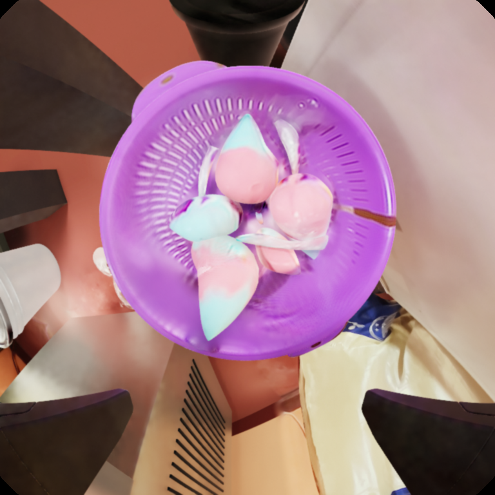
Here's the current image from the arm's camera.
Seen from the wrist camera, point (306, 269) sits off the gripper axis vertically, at 0.8 in up.
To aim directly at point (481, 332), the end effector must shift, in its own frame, down.
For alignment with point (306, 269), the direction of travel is right.
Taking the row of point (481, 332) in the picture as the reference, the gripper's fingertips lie below it.
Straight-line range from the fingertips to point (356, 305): 7.2 in.
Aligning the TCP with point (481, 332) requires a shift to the right.
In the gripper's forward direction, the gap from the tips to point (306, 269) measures 8.6 in.
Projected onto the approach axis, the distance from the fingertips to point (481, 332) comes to 5.9 in.
